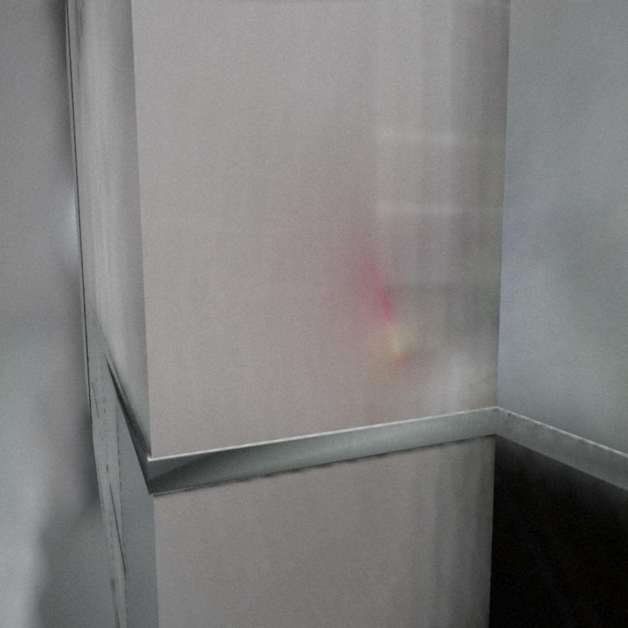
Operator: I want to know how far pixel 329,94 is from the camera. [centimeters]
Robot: 55.3
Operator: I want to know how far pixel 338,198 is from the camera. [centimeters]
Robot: 56.9
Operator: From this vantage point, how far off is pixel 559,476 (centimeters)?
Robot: 60.1
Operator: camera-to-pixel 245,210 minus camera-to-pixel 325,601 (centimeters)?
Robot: -8.4
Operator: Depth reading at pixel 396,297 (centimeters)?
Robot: 60.9
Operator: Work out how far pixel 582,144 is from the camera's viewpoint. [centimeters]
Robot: 55.1
